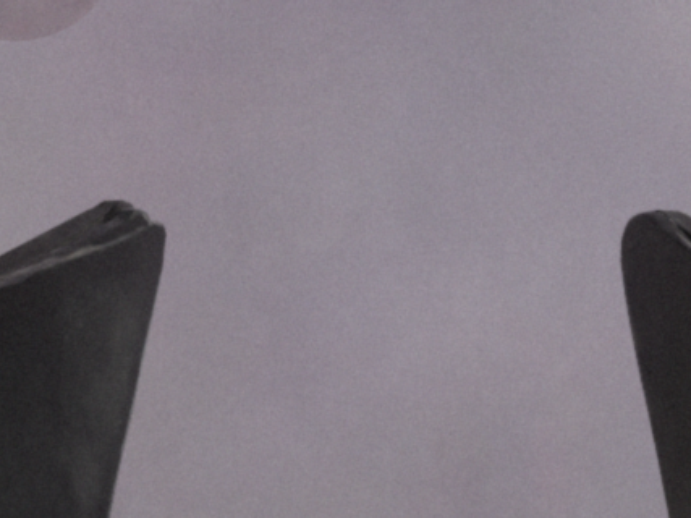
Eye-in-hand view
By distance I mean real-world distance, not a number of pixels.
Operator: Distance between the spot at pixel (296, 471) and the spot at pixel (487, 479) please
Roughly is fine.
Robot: 12 centimetres.
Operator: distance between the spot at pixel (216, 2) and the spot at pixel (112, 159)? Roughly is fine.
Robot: 14 centimetres.
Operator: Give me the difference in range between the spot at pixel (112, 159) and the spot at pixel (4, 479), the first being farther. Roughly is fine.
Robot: 54 centimetres.
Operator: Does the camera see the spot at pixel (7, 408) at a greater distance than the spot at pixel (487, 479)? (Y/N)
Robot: N.
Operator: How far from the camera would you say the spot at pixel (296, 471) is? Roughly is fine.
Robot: 58 centimetres.
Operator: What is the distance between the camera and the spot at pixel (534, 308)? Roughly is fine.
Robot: 59 centimetres.
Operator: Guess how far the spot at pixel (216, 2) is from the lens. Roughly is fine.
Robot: 66 centimetres.
